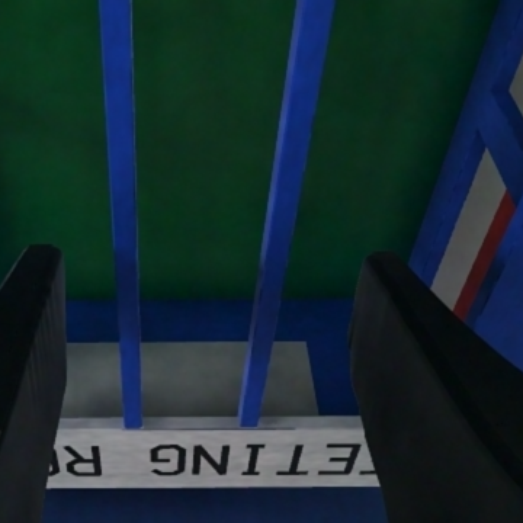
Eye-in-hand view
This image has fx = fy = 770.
Q1. Along the line the hand is pointing, how far ahead of the fingertips does the point at (391, 96) lie (centimetres)? Round it.
A1. 6

Q2. If you want to line up with the point at (391, 96), is it a left or a right move?
A2. right

